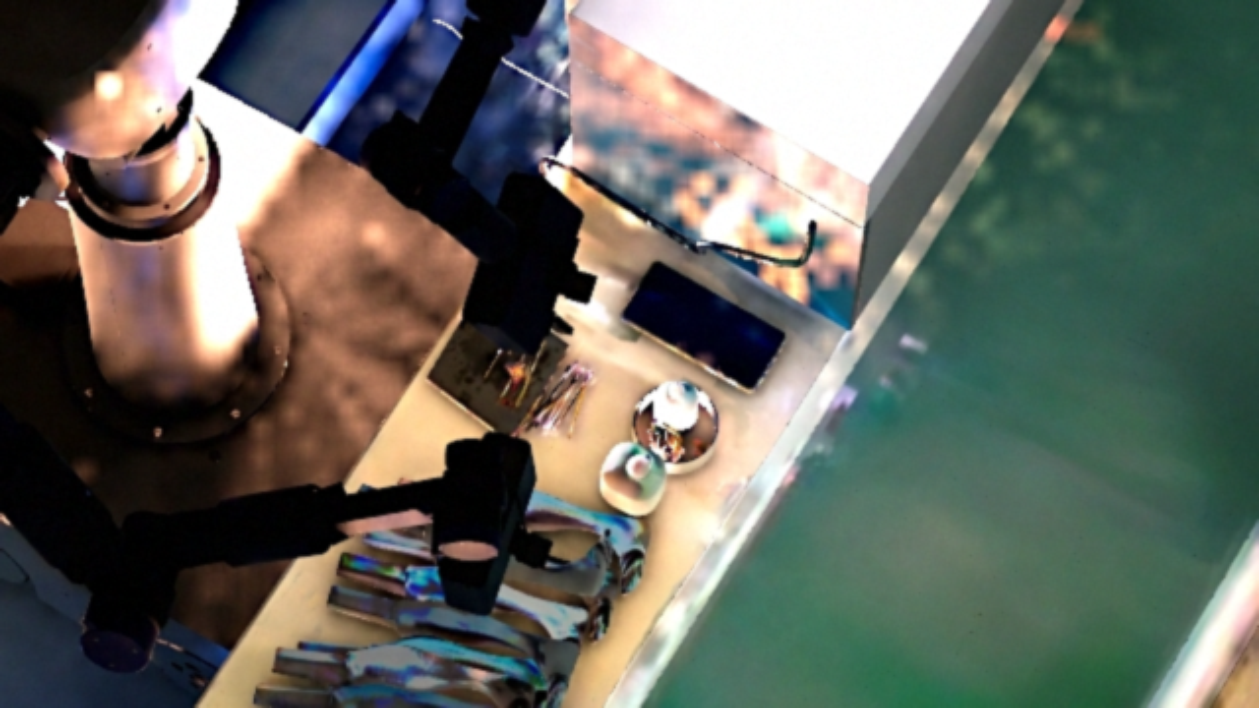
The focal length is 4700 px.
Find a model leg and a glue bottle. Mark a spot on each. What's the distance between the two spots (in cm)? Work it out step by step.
Model leg: pixel (392, 659), depth ≈ 453.0 cm
Glue bottle: pixel (644, 490), depth ≈ 459.9 cm
Difference in the image plane ≈ 29.1 cm
Depth difference = 459.9 − 453.0 = 6.9 cm
Total distance = √(difference in the image plane² + depth difference²) = √(29.1² + 6.9²) = 29.9 cm
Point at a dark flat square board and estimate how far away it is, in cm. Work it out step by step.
Location: (479, 370)
Edges: (450, 340), (542, 393)
Size in pixels = √((542 − 450)² + (393 − 340)²) = 106 px
True size ≈ 10.8 cm
Depth = focal length × true size ÷ size in pixels = 4700 × 10.8 ÷ 106 = 478.9 cm
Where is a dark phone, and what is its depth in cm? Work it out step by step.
Location: (711, 323)
Edges: (635, 288), (772, 365)
Size in pixels = √((772 − 635)² + (365 − 288)²) = 157 px
True size ≈ 15.9 cm
Depth = focal length × true size ÷ size in pixels = 4700 × 15.9 ÷ 157 = 476.0 cm
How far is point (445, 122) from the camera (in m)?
4.226
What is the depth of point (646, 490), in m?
4.599
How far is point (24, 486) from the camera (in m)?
4.149
